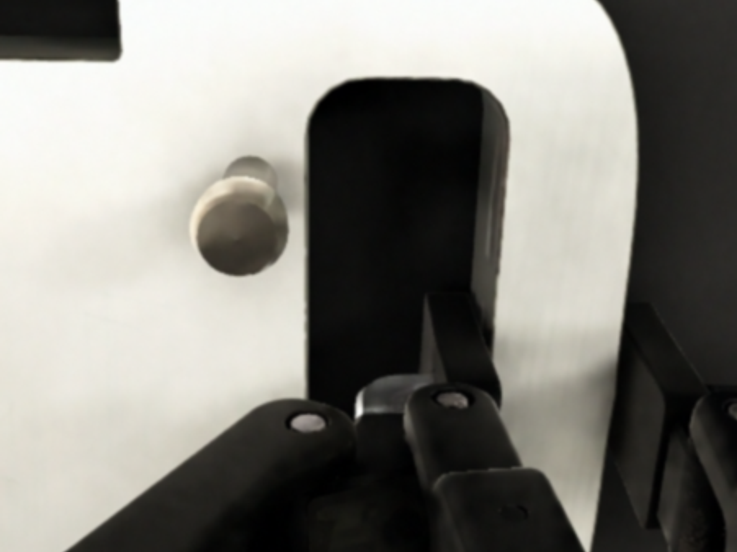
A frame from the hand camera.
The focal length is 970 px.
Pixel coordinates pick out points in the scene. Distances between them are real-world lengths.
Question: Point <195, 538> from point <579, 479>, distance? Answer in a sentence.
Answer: The real-world distance between point <195, 538> and point <579, 479> is approximately 8.2 cm.

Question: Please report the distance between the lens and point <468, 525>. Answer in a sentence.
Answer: In camera coordinates, point <468, 525> has a depth of 9.1 cm.

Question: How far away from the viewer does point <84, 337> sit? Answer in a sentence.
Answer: Point <84, 337> is at a depth of 14.4 cm.

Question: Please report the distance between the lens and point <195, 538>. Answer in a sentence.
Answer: From the viewpoint of this photo, point <195, 538> is 9.4 cm away.

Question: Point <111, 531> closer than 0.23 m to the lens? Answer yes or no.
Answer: Yes.

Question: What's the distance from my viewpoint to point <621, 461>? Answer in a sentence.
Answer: Relative to the camera, point <621, 461> sits at a depth of 15.3 cm.

